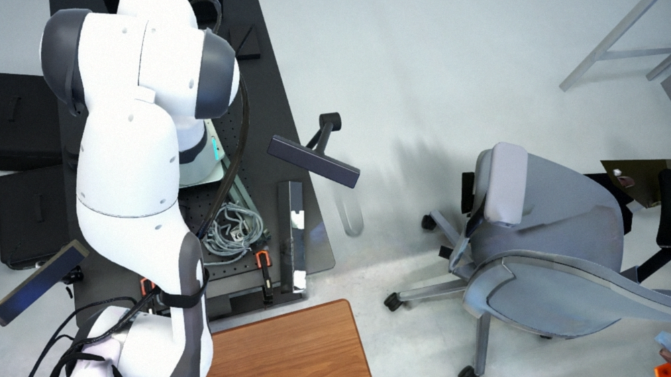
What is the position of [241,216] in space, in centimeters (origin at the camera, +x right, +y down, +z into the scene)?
(-22.8, 6.8, 117.6)

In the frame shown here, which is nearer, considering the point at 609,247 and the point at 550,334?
the point at 550,334

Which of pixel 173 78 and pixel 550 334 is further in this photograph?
pixel 550 334

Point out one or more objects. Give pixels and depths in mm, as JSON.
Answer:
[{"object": "long black bar", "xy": [294, 273], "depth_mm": 1167}, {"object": "grey chair", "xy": [531, 238], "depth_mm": 1518}]

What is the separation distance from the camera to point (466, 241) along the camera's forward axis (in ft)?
4.591

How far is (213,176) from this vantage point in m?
1.193

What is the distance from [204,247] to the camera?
116.1cm

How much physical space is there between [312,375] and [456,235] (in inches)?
41.96

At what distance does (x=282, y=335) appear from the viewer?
1076mm

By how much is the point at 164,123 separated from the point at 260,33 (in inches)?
40.77

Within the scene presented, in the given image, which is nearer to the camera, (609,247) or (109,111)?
(109,111)

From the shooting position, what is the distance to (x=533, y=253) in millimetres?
1102

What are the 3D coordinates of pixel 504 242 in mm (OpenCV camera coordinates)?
(524, 168, 1502)

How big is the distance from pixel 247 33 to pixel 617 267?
4.424 feet

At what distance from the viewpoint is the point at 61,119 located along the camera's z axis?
1249 millimetres

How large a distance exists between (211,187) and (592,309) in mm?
968

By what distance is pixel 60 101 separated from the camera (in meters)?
1.269

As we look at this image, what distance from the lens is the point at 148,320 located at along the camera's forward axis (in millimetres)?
678
